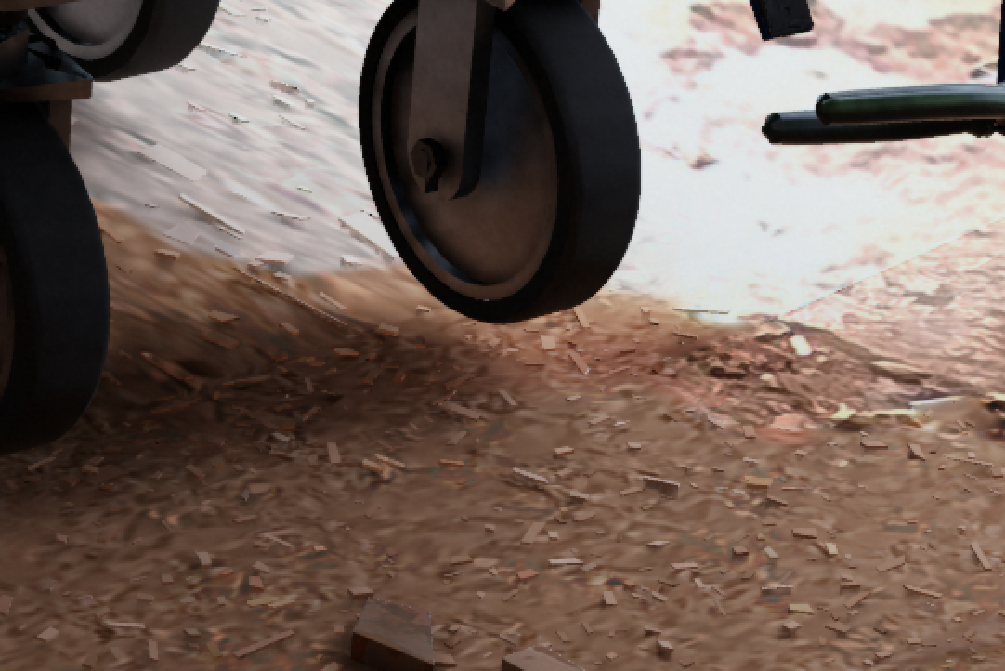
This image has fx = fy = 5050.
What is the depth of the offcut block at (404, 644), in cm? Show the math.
Actual size ≈ 3.8 cm
Edge pixels: (353, 632), (432, 651)
Size in the image = √((432 − 353)² + (651 − 632)²) = 81 px
Distance = focal length × actual size ÷ size in the image = 5050 × 3.8 ÷ 81 = 236.9 cm
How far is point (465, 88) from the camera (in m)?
2.45
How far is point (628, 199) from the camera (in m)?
2.46
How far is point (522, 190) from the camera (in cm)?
247.1
